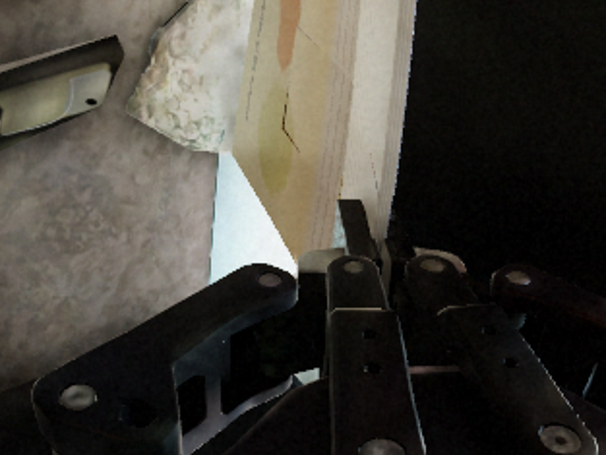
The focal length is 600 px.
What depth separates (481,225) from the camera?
1.152 ft

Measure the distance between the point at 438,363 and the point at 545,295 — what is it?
2.9 cm

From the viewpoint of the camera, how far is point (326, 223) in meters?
0.24

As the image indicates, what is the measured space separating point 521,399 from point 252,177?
0.872 ft

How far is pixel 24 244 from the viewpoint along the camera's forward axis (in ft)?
1.05

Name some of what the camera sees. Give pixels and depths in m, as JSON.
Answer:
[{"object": "book", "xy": [337, 60], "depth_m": 0.214}]

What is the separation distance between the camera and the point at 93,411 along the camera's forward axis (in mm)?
81

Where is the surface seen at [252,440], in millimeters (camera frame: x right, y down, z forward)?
(-7, 31, 83)

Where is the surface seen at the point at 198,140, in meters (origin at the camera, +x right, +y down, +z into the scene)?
(-0.067, -0.055, 0.377)

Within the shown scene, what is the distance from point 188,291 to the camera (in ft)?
1.46

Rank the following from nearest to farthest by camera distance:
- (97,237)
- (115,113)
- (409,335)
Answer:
(409,335) → (115,113) → (97,237)

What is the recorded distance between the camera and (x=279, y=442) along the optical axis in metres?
0.08

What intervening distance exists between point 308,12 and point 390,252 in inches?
5.70

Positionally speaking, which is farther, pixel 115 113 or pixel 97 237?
pixel 97 237

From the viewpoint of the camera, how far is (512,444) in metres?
0.08

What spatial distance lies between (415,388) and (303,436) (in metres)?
0.02

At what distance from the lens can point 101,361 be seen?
0.09 meters
